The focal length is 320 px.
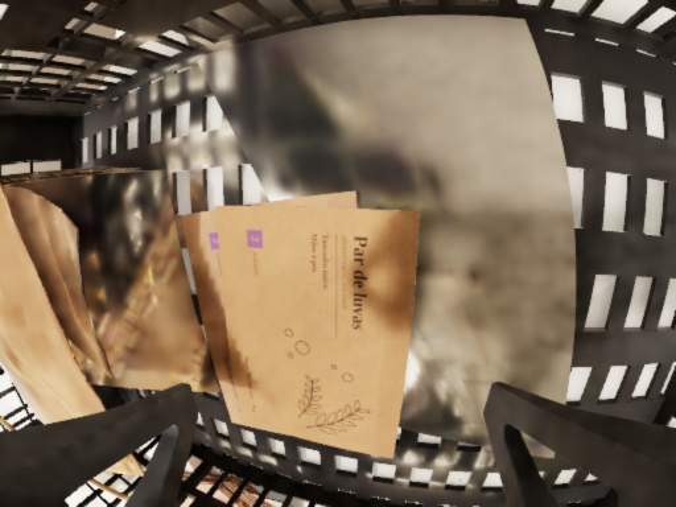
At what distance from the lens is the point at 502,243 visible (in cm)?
14.6

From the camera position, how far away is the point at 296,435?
0.214m

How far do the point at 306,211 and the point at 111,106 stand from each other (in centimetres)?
22.1

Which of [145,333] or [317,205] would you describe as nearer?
[317,205]

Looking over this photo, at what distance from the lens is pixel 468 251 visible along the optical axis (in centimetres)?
15.3

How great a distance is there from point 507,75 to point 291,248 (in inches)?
5.97

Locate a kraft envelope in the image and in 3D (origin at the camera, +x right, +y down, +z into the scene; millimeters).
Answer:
(284,300), at (-33, 29, 191)

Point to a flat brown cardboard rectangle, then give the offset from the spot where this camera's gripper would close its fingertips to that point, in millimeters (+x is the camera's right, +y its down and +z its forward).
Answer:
(210, 277), offset (-90, -31, 120)

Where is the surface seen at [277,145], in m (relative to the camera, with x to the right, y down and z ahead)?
(-0.034, -0.061, 0.172)

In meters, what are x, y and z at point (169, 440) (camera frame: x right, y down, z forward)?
(-0.050, 0.055, 0.073)

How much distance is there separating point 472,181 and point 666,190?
0.127 meters

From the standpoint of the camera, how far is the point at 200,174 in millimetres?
197

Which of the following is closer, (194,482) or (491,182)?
(491,182)

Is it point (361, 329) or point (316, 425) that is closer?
point (361, 329)

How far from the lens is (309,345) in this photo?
0.192 metres

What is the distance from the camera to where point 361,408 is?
7.50 inches

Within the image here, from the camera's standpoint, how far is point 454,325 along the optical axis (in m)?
0.163

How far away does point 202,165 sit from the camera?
195mm

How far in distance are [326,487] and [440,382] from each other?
161 millimetres
